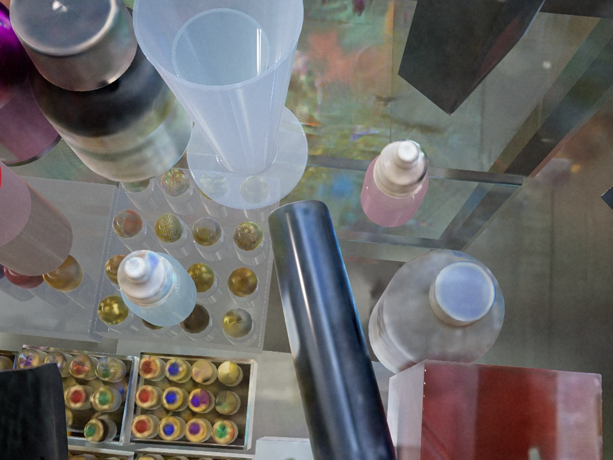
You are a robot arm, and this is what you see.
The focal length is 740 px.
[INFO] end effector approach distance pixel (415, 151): 20.0 centimeters
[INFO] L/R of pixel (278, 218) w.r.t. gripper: left
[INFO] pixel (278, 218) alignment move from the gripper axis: 2.5 centimeters left, then 2.7 centimeters down
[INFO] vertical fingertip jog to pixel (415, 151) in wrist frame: 0.6 centimeters up
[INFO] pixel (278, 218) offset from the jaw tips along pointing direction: 23.6 centimeters
